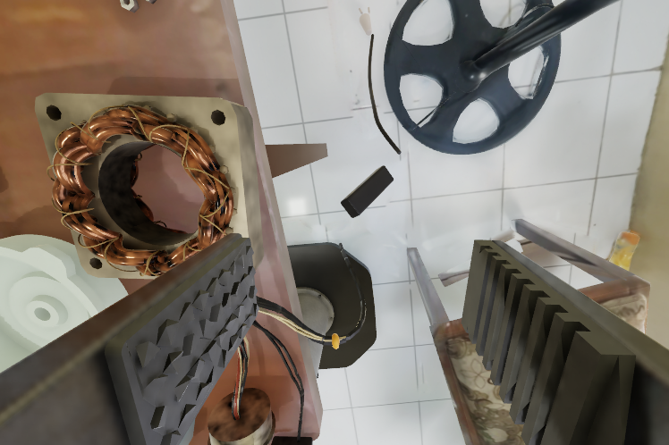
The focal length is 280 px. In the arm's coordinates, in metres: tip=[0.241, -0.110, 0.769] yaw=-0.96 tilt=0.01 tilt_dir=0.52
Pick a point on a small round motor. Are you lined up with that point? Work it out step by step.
Small round motor: at (249, 435)
Going straight down, the gripper lands at: (363, 153)
Gap right in the image ≈ -0.073 m
Gap up in the image ≈ -0.157 m
Image right, in the arm's axes = (cos(yaw), sin(yaw)) = (cos(-0.96), sin(-0.96)) = (0.574, -0.819)
Image up, in the arm's axes = (-sin(yaw), cos(yaw)) = (0.819, 0.574)
Move = gap right * image right + gap up * image up = -0.073 * (0.574, -0.819) + (-0.157) * (0.819, 0.574) = (-0.170, -0.030) m
Target = tip + move = (0.241, -0.110) + (-0.170, -0.030) = (0.071, -0.140) m
Distance to move = sqrt((-0.170)^2 + (-0.030)^2) = 0.173 m
Lined up (within 0.02 m)? 0.173 >= 0.02, so no
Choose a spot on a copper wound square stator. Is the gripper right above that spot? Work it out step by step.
Copper wound square stator: at (99, 196)
Going straight down, the gripper lands at: (363, 153)
Gap right in the image ≈ -0.137 m
Gap up in the image ≈ 0.005 m, after correcting for the viewing angle (in raw pixels, the point is below the landing spot)
Image right, in the arm's axes = (cos(yaw), sin(yaw)) = (cos(-0.96), sin(-0.96)) = (0.574, -0.819)
Image up, in the arm's axes = (-sin(yaw), cos(yaw)) = (0.819, 0.574)
Move = gap right * image right + gap up * image up = -0.137 * (0.574, -0.819) + 0.005 * (0.819, 0.574) = (-0.075, 0.115) m
Target = tip + move = (0.241, -0.110) + (-0.075, 0.115) = (0.166, 0.005) m
Distance to move = sqrt((-0.075)^2 + 0.115^2) = 0.137 m
Lined up (within 0.02 m)? 0.137 >= 0.02, so no
